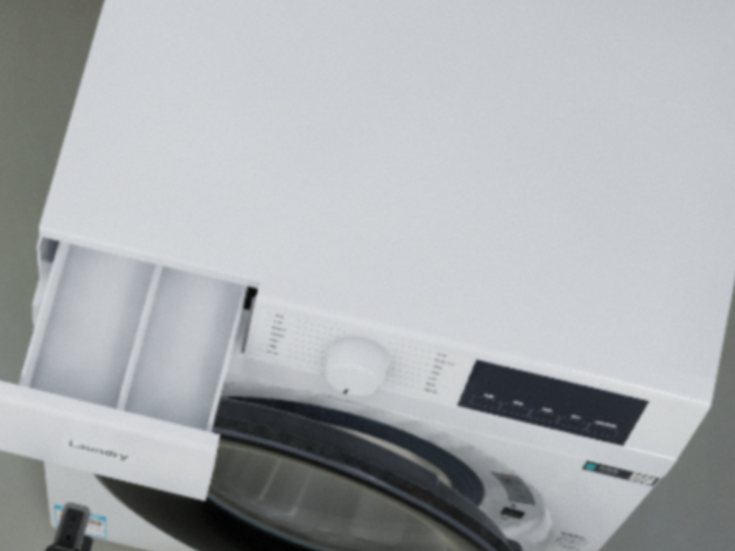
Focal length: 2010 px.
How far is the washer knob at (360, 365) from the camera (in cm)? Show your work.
Physical size: about 5.2 cm
Endpoints: (326, 365), (386, 365)
Size in the image = 386 - 326 = 60 px
Depth = focal length * physical size / size in the image = 2010 * 5.2 / 60 = 174.2 cm
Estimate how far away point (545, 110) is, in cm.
177.5
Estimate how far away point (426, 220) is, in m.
1.75
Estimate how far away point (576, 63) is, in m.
1.79
